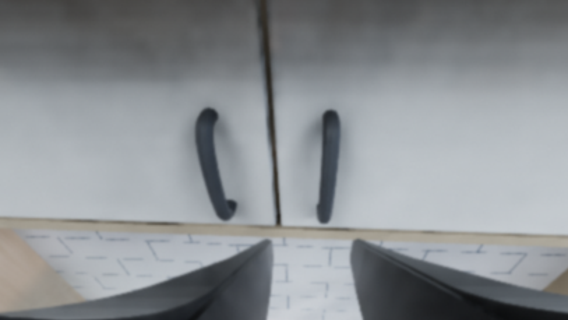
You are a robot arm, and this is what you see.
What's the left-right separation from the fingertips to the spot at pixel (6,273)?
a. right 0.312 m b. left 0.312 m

b

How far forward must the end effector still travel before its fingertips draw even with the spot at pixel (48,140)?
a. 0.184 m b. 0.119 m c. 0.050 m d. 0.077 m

c

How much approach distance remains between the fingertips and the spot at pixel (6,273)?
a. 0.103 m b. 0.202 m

a

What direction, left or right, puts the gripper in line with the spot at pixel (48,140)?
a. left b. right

a

